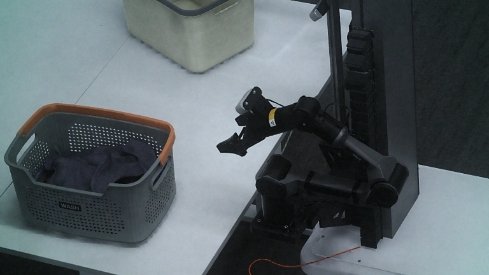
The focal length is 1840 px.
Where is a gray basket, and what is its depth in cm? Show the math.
Pixel: (47, 122)
Endpoints: (3, 158), (176, 186)
Size in the image = sqrt((176 - 3)^2 + (186 - 158)^2) = 175 px
Real size: about 42.0 cm
Depth = focal length * real size / size in the image = 1840 * 42.0 / 175 = 441.6 cm
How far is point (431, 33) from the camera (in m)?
6.303
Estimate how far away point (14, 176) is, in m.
4.375
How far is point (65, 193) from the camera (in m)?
4.404
